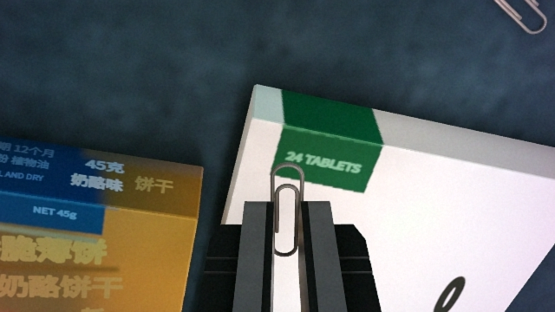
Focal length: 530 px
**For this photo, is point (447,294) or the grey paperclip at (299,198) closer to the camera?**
The grey paperclip at (299,198).

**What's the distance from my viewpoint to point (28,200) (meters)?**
0.164 meters.

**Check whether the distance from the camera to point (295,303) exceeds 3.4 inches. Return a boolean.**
True

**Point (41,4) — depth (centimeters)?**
15.8 centimeters.

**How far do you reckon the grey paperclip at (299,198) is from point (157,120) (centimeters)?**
7.8 centimeters.

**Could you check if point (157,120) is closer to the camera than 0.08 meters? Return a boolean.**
False

